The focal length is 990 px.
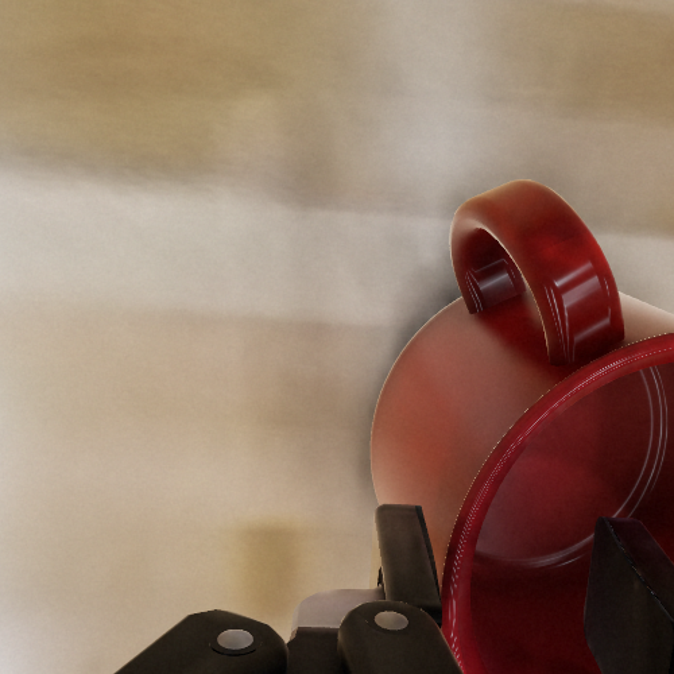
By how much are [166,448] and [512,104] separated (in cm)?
11.4

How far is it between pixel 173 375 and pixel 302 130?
0.063m

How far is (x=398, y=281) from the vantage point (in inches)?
9.18

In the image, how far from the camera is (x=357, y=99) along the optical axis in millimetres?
222

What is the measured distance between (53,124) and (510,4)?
0.345ft

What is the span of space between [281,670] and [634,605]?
0.189 ft

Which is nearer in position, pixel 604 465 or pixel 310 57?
pixel 310 57

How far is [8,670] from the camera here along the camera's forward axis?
237 mm

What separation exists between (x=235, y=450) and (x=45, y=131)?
8.4cm

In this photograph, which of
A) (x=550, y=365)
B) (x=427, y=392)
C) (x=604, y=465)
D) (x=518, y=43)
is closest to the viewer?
(x=550, y=365)

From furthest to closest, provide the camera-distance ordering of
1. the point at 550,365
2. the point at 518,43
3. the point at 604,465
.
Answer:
the point at 604,465 → the point at 518,43 → the point at 550,365

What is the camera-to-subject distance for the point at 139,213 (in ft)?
0.720

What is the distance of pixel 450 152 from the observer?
0.229 metres

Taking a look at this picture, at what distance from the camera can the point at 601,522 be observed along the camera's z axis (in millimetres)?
160

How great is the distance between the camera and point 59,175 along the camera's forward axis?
215mm

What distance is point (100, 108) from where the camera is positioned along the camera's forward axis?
0.213 m

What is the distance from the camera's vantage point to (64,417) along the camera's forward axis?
0.226m

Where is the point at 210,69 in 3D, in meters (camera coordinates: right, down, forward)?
(-0.028, -0.058, 0.215)

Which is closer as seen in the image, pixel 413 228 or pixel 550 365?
pixel 550 365

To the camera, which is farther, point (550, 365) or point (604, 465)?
point (604, 465)

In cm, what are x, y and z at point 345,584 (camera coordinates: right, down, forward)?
(0.2, 6.2, 24.8)

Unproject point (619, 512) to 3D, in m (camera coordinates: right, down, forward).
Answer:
(0.071, 0.044, 0.252)

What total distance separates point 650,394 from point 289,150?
0.352ft
